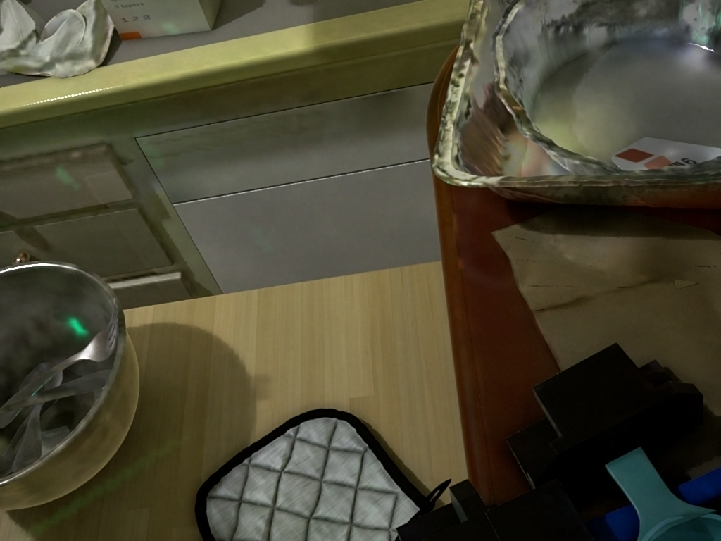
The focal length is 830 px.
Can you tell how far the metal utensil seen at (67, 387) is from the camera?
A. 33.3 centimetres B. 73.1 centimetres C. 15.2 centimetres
B. 73.1 centimetres
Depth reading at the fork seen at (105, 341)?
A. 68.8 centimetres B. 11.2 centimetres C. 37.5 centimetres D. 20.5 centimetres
A. 68.8 centimetres
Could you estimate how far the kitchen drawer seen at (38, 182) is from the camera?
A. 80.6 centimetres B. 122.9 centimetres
B. 122.9 centimetres
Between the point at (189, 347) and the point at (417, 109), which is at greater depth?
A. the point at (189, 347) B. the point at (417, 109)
B. the point at (417, 109)
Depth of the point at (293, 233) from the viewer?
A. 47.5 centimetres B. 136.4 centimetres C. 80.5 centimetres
B. 136.4 centimetres
